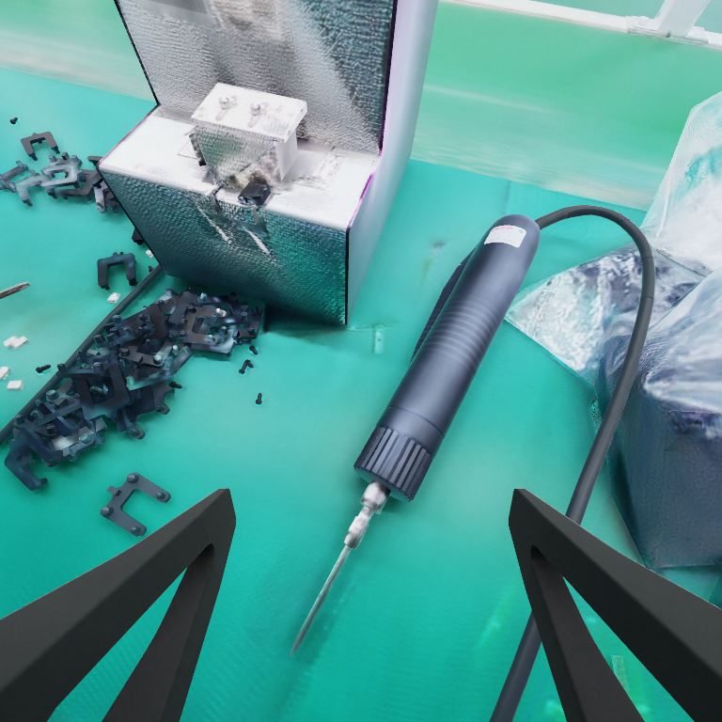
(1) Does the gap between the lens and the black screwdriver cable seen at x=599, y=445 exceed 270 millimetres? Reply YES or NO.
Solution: NO.
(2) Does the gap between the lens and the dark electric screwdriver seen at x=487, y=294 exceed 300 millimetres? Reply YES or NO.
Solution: NO.
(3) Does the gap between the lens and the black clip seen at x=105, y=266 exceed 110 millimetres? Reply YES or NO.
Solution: YES.
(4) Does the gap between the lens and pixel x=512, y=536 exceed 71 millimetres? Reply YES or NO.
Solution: YES.
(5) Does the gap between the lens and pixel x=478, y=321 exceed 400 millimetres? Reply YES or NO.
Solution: NO.
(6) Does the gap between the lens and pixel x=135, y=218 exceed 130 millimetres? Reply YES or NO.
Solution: YES.
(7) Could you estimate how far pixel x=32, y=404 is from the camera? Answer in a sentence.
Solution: Its depth is about 192 millimetres.
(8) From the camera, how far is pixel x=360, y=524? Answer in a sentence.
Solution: The depth is 160 millimetres.
